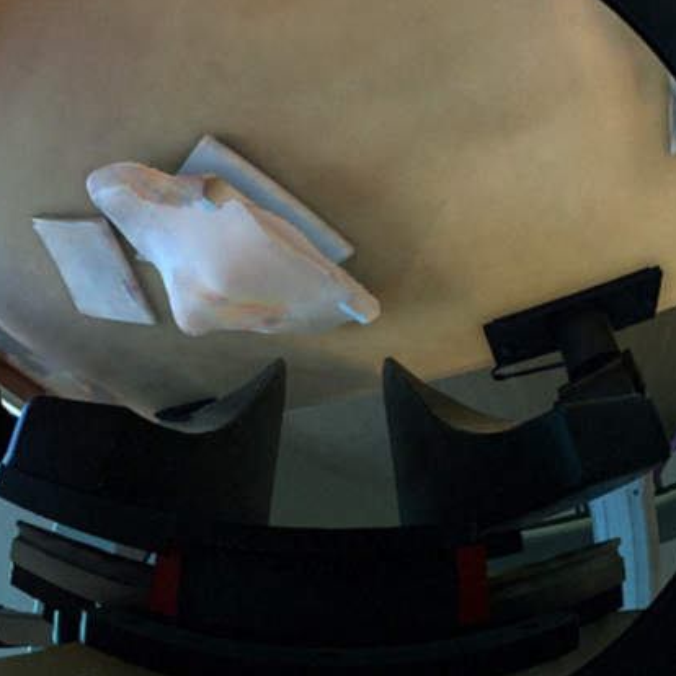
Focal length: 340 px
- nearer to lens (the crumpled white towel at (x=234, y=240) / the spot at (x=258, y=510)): The spot at (x=258, y=510).
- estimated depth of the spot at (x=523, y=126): 0.180 m.
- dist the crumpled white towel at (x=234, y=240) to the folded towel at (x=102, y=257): 0.195 m.
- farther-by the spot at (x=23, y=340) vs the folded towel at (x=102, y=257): 0.201 m.
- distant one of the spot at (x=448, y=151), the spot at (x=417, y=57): The spot at (x=448, y=151).
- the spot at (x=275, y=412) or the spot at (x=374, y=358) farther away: The spot at (x=374, y=358).
